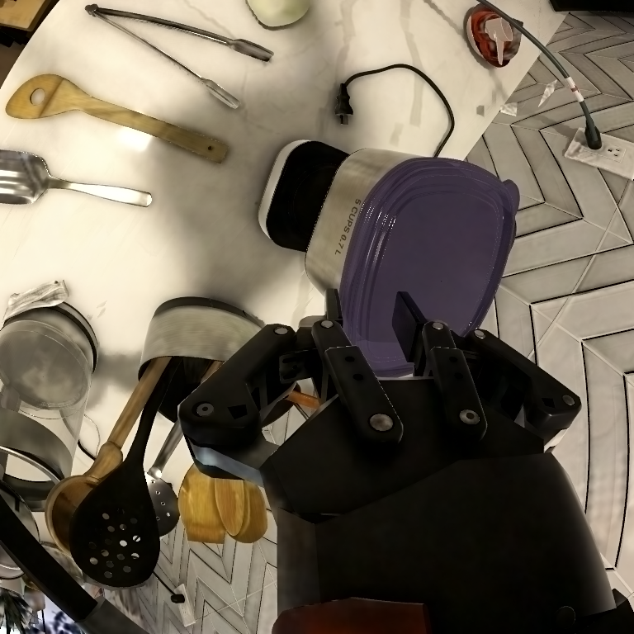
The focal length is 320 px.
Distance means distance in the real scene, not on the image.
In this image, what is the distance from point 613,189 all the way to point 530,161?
15.1cm

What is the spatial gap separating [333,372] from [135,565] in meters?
0.226

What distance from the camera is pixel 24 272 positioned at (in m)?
0.289

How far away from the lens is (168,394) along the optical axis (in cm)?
35.3

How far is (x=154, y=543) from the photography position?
0.178 metres

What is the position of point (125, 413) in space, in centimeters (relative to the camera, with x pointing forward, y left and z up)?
(25.5, 18.2, -9.2)

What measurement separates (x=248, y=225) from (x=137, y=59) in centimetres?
26.7

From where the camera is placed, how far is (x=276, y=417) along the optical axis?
0.423m

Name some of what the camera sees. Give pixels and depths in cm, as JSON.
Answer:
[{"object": "power cord", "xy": [593, 138], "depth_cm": 27.5}, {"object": "utensil", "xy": [63, 512], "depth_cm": 16.8}, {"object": "black slotted spoon", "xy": [120, 489], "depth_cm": 20.7}, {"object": "crumpled plastic bag", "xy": [53, 293], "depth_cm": 31.1}]

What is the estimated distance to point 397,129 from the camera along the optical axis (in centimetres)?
41.2

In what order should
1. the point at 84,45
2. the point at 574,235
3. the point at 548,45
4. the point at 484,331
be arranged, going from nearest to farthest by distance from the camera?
the point at 484,331, the point at 84,45, the point at 574,235, the point at 548,45

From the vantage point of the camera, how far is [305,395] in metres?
0.413

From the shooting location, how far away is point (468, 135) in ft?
1.526

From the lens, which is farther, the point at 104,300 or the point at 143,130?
the point at 104,300

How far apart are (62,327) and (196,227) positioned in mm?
218

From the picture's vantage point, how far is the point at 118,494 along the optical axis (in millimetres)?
203

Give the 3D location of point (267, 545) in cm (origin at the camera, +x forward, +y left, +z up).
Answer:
(46.8, 8.9, -41.5)

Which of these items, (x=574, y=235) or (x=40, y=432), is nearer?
(x=40, y=432)
